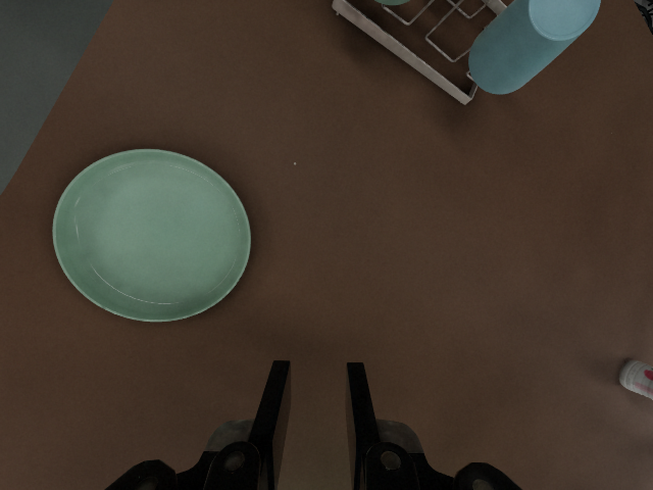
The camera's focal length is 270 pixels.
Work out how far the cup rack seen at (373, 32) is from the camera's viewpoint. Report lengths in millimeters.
325 mm.
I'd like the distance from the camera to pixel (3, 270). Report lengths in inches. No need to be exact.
11 in.
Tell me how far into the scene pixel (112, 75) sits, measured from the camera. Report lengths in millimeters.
269 mm.
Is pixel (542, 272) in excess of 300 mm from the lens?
Yes.
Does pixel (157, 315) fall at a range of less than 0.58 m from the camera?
Yes.
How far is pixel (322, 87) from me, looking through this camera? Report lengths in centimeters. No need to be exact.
33 cm.
